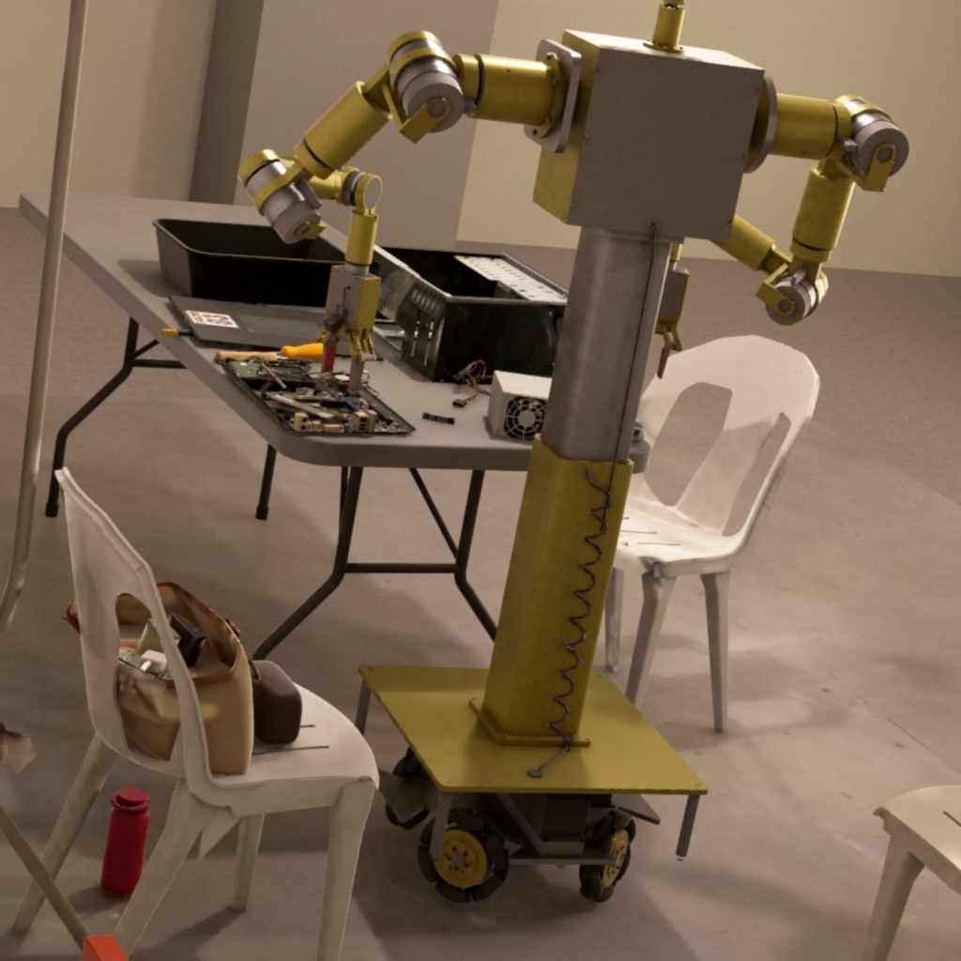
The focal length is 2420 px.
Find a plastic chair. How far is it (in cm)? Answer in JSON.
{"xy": [295, 776], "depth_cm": 362.2}
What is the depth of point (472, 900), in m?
4.277
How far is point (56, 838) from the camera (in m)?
3.867
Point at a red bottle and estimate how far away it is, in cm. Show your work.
Position in the image: (123, 849)
Edge pixels: (105, 849), (144, 855)
Apparent span = √((144 - 105)² + (855 - 849)²) = 39 px
Physical span ≈ 6.6 cm
Depth = focal length · physical span / apparent span = 2420 · 6.6 / 39 = 409.5 cm
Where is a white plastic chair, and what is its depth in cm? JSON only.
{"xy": [753, 373], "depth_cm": 522.9}
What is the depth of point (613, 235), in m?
3.976
